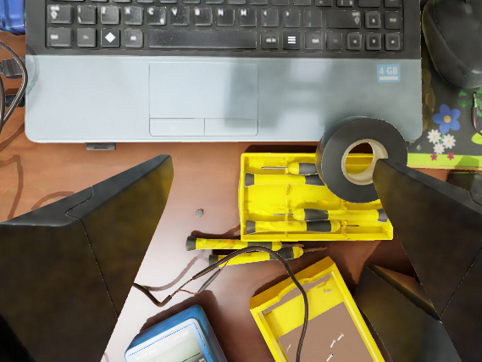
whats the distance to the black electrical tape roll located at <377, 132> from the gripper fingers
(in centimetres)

13.1 centimeters

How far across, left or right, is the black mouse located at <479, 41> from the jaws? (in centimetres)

right: 18.7 centimeters

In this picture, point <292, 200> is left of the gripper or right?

right

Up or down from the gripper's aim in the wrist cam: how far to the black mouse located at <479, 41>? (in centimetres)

up: 3.9 centimeters

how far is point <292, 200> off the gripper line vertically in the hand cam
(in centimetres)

down: 9.4 centimeters

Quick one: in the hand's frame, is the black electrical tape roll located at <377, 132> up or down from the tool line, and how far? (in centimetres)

down: 2.4 centimeters

